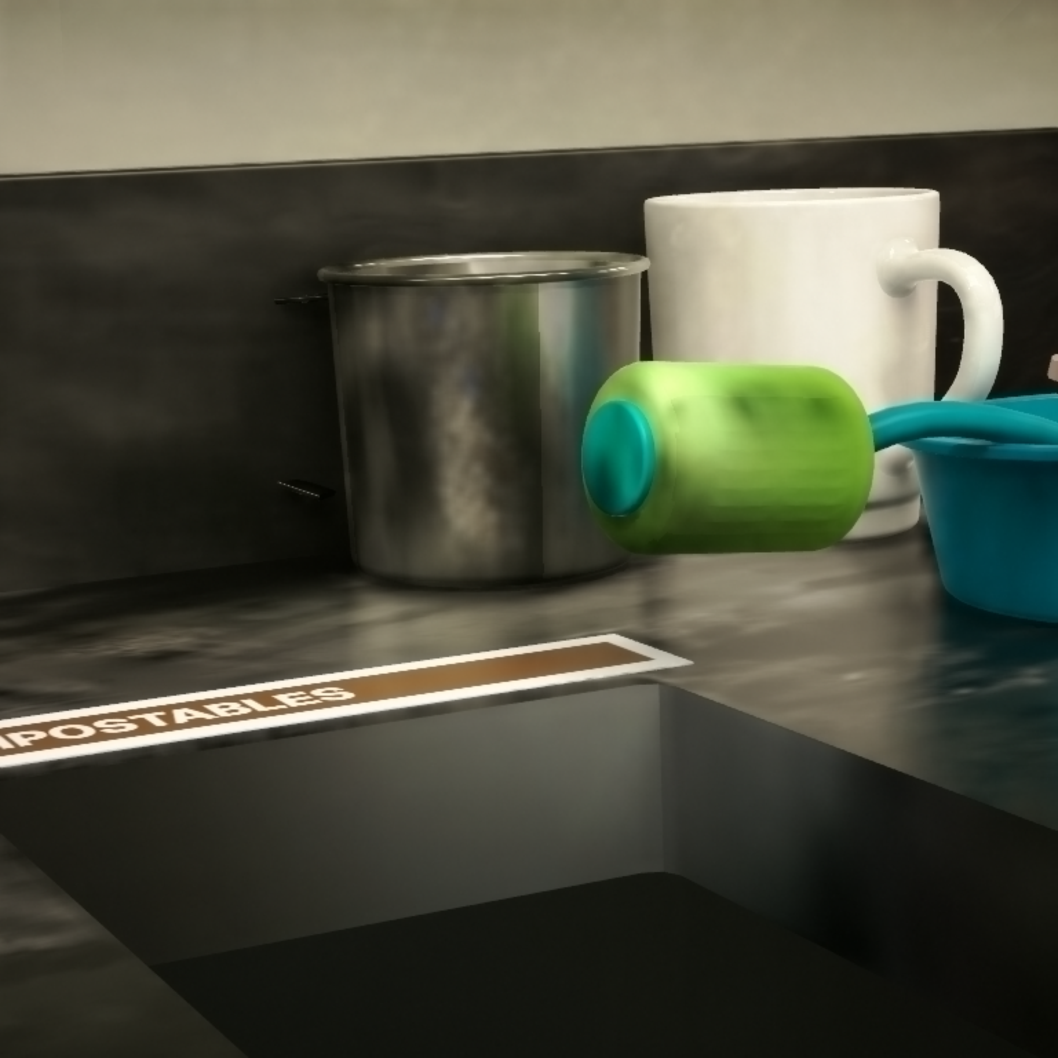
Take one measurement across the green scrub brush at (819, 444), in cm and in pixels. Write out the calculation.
Real span ~ 3.8 cm
Edges: (819, 366), (819, 549)
Span in pixels = 549 - 366 = 183 px
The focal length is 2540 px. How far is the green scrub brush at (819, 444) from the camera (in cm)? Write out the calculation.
Depth = focal length * real span / span in pixels = 2540 * 3.8 / 183 = 52.7 cm
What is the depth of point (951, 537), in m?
0.58
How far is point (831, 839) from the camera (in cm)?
47.0
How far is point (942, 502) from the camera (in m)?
0.58
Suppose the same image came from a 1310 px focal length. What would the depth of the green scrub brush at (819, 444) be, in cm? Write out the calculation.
Depth = focal length * real span / span in pixels = 1310 * 3.8 / 183 = 27.2 cm
